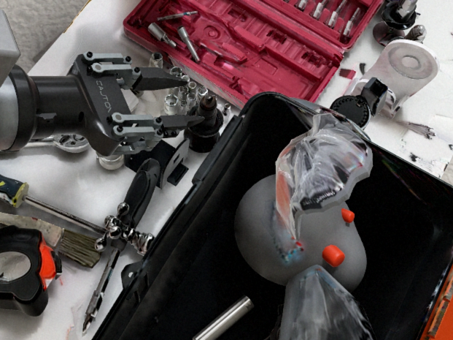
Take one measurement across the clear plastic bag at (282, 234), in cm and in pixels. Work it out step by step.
True size ≈ 11.1 cm
Opposite edges: (235, 236), (357, 231)
Apparent size = sqrt((357 - 235)^2 + (236 - 231)^2) = 122 px
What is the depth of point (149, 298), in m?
0.538
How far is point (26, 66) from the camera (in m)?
1.289
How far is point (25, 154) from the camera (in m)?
0.680
